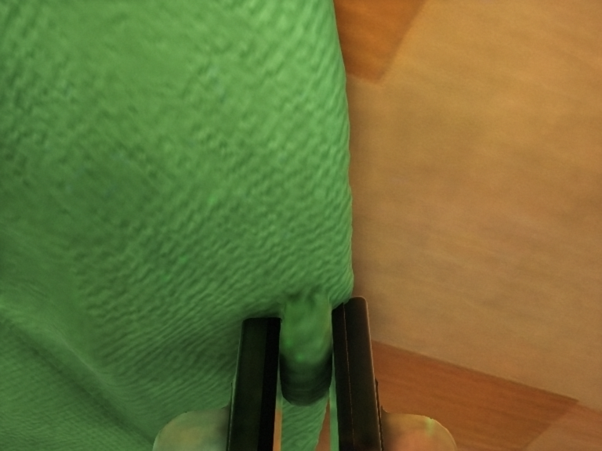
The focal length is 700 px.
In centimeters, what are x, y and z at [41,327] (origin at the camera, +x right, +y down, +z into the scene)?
(-5.3, 2.1, 14.4)

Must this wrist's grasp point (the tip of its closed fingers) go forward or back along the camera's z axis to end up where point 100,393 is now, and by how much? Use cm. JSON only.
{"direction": "forward", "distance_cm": 2.1}

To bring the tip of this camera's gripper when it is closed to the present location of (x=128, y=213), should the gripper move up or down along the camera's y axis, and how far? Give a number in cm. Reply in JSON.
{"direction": "up", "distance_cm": 2.2}

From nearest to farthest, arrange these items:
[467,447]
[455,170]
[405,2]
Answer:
[405,2]
[455,170]
[467,447]

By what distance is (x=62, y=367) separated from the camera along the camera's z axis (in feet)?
0.521

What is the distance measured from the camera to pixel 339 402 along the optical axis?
113 mm

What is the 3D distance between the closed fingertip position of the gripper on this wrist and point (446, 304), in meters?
0.033

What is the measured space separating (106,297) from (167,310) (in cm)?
1.0

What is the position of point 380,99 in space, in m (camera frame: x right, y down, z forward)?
(0.014, -0.022, 0.121)

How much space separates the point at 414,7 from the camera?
0.362 ft

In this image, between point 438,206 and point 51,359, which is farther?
point 51,359

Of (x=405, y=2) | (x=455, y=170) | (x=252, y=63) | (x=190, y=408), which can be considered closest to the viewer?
(x=252, y=63)

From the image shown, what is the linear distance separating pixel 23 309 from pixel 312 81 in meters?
0.085

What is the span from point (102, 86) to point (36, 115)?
0.038 ft

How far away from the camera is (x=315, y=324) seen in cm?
12.1

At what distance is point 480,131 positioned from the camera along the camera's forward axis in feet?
0.409

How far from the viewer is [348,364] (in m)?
0.121

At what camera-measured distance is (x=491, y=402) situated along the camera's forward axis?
0.176m

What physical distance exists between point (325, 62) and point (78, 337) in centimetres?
7.2

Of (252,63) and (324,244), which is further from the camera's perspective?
(324,244)

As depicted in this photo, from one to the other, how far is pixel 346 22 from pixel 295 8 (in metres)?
0.031

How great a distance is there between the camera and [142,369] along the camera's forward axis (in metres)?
0.134

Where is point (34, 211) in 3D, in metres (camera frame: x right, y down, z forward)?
(-0.041, -0.002, 0.109)

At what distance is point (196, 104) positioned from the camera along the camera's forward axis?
93 millimetres

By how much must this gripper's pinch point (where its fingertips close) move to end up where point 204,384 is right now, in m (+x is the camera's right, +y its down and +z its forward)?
(-0.021, 0.013, 0.003)

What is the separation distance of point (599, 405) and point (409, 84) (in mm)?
105

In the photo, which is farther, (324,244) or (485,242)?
(485,242)
